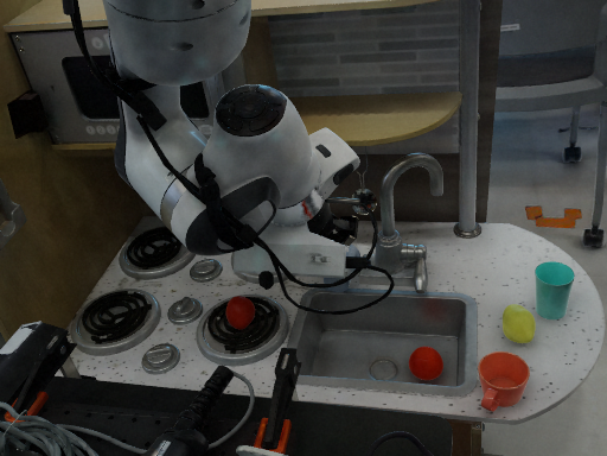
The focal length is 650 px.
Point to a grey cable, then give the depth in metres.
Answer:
[34,435], 0.603 metres

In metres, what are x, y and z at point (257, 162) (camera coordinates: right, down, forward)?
(-0.044, -0.064, 0.632)

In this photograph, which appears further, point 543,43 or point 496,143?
point 496,143

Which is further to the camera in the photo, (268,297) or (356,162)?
(268,297)

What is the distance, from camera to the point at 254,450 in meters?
0.45

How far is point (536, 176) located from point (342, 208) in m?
1.26

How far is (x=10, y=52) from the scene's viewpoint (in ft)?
2.84

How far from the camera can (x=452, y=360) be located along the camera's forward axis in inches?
36.43

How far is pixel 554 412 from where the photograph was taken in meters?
1.42

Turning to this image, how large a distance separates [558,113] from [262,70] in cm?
188.9

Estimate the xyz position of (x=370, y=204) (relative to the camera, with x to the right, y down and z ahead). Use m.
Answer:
(0.104, -0.036, 1.013)

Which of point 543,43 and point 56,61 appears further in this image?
point 543,43

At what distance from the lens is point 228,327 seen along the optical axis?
92.1 cm

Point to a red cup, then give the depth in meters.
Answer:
[509, 380], 0.800 meters

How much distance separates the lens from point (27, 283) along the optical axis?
0.91 metres

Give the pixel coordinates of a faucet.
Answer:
[387,213]

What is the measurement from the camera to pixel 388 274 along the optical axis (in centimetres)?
74.1

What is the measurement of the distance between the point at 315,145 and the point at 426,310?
32.9 centimetres

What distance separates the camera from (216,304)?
0.97 meters

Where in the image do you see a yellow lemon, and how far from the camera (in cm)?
[525,325], 82.7 cm

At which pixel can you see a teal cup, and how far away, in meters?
(553,295), 0.844 meters

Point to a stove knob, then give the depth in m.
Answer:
(160,359), 0.897 m

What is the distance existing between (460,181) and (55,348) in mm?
619
